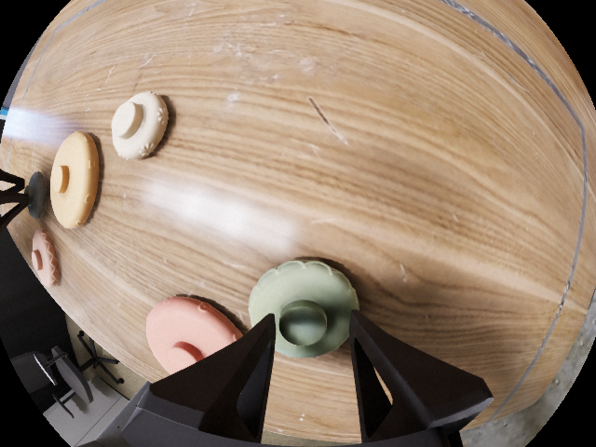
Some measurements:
the depth at the small cream disc located at 138,121 in cm? Just the number.
Answer: 10.7
the depth at the orange disc located at 74,175 in cm? Just the number.
Answer: 11.7
the depth at the point at 309,197 in cm? Just the number.
Answer: 12.8
